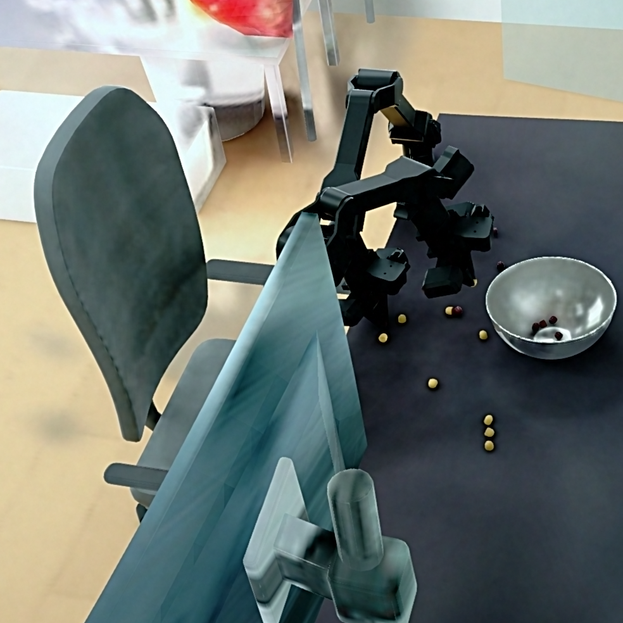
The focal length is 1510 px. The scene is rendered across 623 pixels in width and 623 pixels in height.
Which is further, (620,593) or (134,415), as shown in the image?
(134,415)

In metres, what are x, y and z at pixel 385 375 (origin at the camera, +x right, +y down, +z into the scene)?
(0.122, 0.106, 2.499)

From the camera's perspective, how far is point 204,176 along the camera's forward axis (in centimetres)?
415.0

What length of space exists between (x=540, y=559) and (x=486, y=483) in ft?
0.544

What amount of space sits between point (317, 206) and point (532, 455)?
51.7 cm

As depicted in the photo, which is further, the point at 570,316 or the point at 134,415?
the point at 134,415

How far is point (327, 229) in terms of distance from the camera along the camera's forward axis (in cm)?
243.8

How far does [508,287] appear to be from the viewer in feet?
8.304

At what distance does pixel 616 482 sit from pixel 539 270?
43.2cm

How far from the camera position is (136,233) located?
9.184 feet

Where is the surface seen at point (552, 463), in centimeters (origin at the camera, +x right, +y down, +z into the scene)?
(37.0, 23.3, 231.3)

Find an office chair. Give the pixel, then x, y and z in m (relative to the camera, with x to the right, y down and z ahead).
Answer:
[125,156], at (-0.340, -0.283, 2.749)

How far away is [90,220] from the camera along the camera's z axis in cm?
265.4

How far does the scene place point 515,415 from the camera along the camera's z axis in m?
2.396

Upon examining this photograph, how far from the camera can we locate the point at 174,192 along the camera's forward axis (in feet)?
9.446

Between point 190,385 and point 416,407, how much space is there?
76.7cm

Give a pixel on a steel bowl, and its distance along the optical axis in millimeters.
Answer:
(546, 278), 2545 millimeters

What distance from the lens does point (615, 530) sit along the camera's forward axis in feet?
7.227

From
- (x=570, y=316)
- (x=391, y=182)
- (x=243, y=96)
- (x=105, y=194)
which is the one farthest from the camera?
(x=243, y=96)
